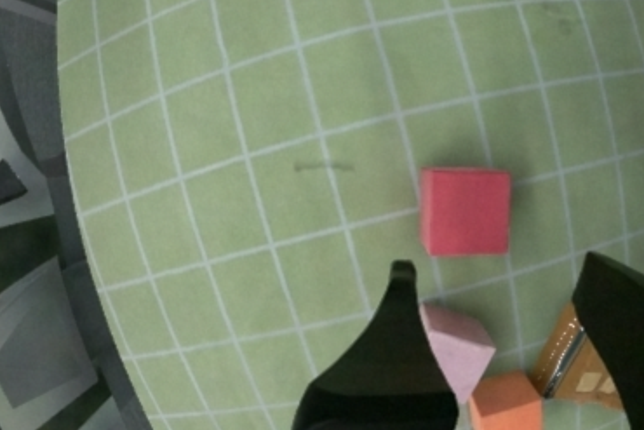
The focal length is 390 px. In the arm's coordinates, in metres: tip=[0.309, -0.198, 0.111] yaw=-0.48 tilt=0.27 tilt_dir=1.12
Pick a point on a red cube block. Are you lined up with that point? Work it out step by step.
Red cube block: at (470, 218)
Going straight down, the gripper lands at: (469, 251)
Gap right in the picture ~ -0.001 m
Gap up in the picture ~ 0.014 m
Picture right, in the arm's axes = (cos(yaw), sin(yaw)) = (cos(-0.48), sin(-0.48)) = (0.887, -0.462)
Picture up, in the arm's axes = (-sin(yaw), cos(yaw)) = (0.462, 0.887)
Move = gap right * picture right + gap up * picture up = -0.001 * (0.887, -0.462) + 0.014 * (0.462, 0.887) = (0.006, 0.013) m
Target = tip + move = (0.309, -0.198) + (0.006, 0.013) = (0.315, -0.185) m
Distance to move = sqrt(0.006**2 + 0.013**2) = 0.014 m
Lined up (within 0.02 m)? 0.014 < 0.02, so yes
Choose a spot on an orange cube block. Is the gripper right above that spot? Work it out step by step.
Orange cube block: at (505, 408)
Going straight down, the gripper lands at: (469, 251)
Gap right in the picture ~ 0.026 m
Gap up in the picture ~ -0.087 m
Picture right, in the arm's axes = (cos(yaw), sin(yaw)) = (cos(-0.48), sin(-0.48)) = (0.887, -0.462)
Picture up, in the arm's axes = (-sin(yaw), cos(yaw)) = (0.462, 0.887)
Move = gap right * picture right + gap up * picture up = 0.026 * (0.887, -0.462) + (-0.087) * (0.462, 0.887) = (-0.017, -0.089) m
Target = tip + move = (0.309, -0.198) + (-0.017, -0.089) = (0.292, -0.287) m
Distance to move = sqrt((-0.017)**2 + (-0.089)**2) = 0.091 m
Lined up (within 0.02 m)? 0.091 >= 0.02, so no
